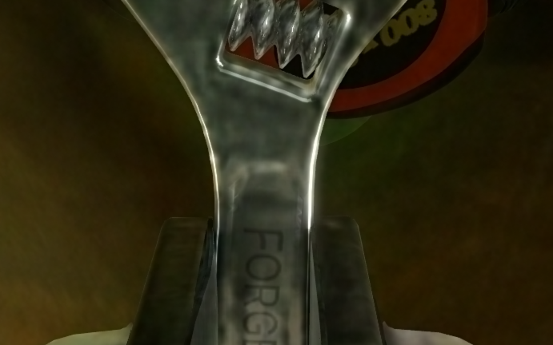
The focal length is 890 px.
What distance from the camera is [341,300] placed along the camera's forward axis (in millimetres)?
101

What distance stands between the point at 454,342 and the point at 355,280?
0.045 feet

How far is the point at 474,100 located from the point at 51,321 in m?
0.17

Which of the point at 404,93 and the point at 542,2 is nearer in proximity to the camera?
the point at 404,93

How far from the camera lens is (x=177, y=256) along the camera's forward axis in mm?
112

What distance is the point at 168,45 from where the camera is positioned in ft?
0.35

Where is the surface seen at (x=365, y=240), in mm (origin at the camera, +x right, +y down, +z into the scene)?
(29, 23, 295)

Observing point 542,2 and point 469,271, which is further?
point 542,2

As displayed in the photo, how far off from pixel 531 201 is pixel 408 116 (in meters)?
0.09

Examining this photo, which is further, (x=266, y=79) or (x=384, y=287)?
(x=384, y=287)

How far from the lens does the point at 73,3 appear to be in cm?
28.6

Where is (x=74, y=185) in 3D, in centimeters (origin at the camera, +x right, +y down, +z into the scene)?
(-5.3, 0.3, 23.3)

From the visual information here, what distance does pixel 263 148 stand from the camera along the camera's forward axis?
11.4 centimetres

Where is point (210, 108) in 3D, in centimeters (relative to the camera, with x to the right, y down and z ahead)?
(-0.8, -0.8, 11.2)

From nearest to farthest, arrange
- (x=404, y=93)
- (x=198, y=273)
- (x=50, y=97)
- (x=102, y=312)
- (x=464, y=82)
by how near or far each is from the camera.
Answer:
1. (x=198, y=273)
2. (x=102, y=312)
3. (x=50, y=97)
4. (x=404, y=93)
5. (x=464, y=82)

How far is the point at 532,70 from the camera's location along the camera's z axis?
0.994 feet

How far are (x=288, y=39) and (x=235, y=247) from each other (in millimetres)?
31

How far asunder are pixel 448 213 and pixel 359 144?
0.249ft

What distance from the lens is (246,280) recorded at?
0.12 meters

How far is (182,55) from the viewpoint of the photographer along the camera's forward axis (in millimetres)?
109

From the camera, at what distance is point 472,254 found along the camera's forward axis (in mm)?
255

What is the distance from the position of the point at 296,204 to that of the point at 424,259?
0.516 ft

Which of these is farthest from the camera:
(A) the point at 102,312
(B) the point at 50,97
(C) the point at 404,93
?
(C) the point at 404,93
